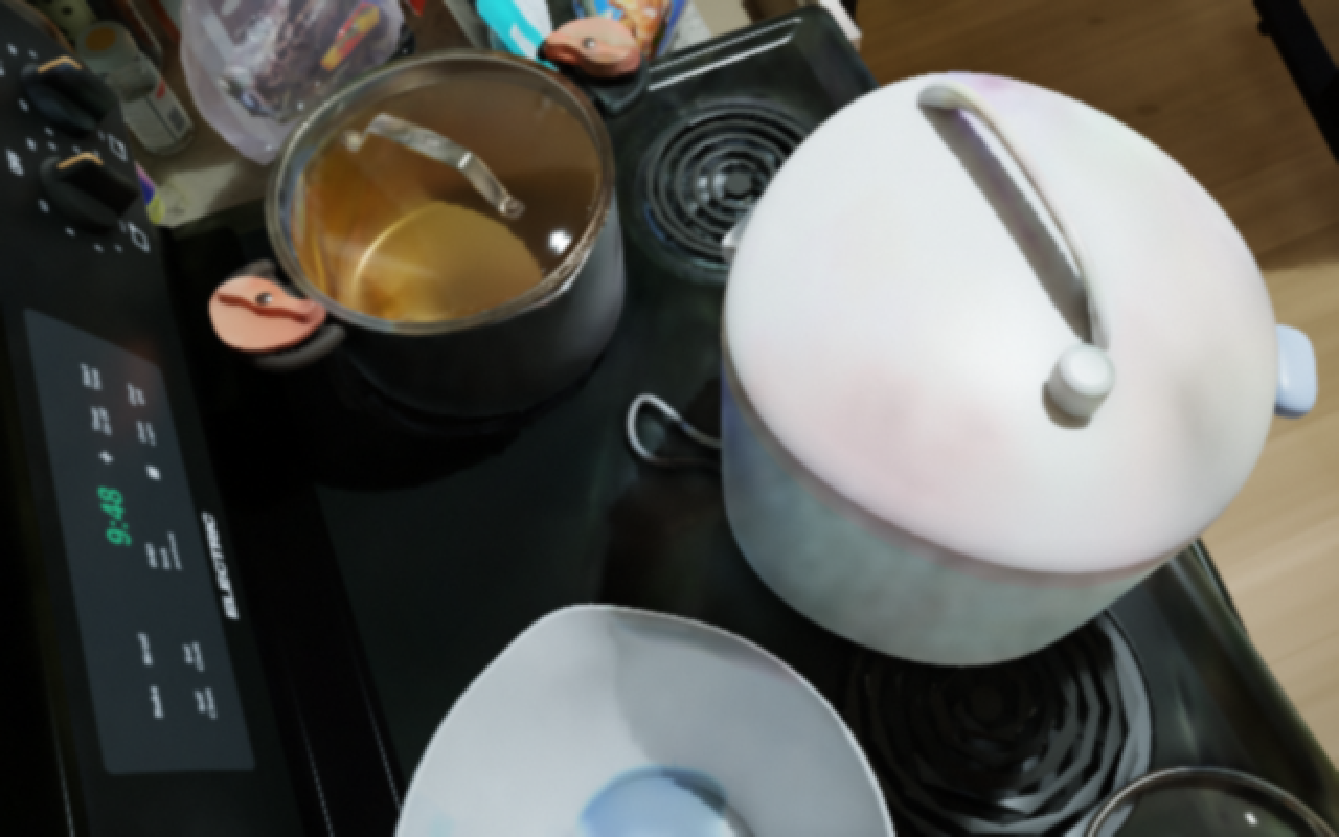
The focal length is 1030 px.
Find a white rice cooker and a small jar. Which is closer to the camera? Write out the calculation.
White rice cooker: at (946, 455), depth ≈ 45.5 cm
Small jar: at (149, 107), depth ≈ 87.4 cm
Compare the depths: 45.5 < 87.4
Closer to the camera: white rice cooker
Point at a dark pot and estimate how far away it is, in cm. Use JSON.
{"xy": [455, 375], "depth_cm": 67.4}
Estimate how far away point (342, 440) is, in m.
0.76
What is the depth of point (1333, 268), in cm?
182.2
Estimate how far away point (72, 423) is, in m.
0.49
